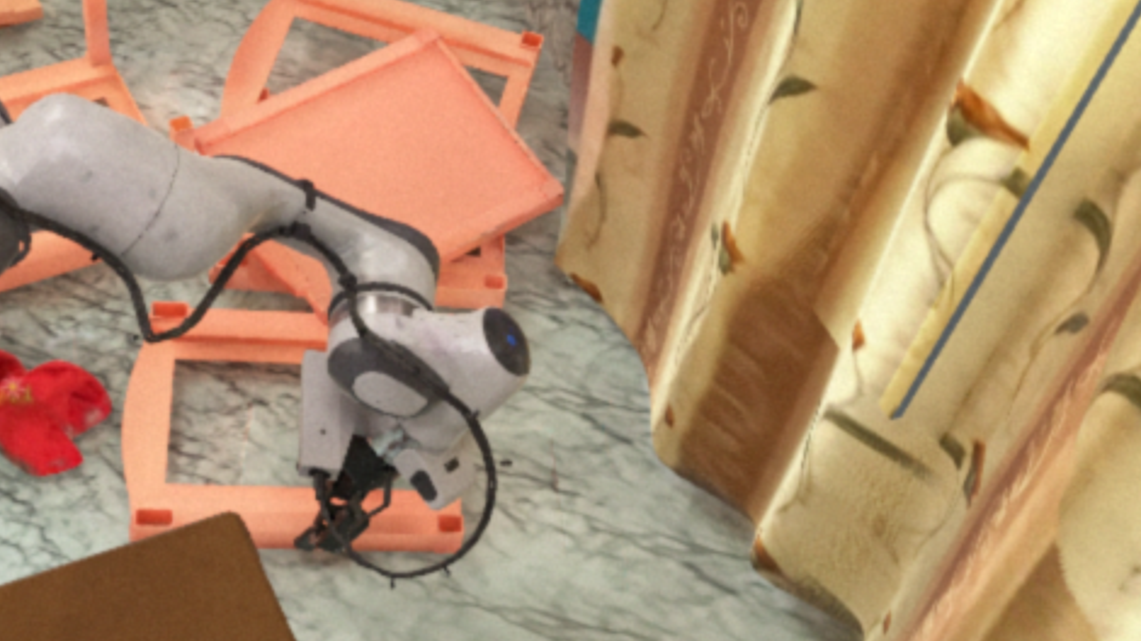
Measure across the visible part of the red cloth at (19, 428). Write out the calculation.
Actual size ~ 10.8 cm
Opposite edges: (12, 465), (32, 369)
Size in the image = sqrt((32 - 12)**2 + (465 - 369)**2) = 98 px
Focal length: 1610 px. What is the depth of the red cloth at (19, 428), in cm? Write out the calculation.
Depth = focal length * actual size / size in the image = 1610 * 10.8 / 98 = 177.4 cm
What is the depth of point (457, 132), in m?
1.924
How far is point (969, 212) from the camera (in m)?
1.199
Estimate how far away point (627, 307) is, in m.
1.795
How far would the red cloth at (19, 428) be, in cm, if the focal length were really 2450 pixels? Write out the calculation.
Depth = focal length * actual size / size in the image = 2450 * 10.8 / 98 = 270.0 cm
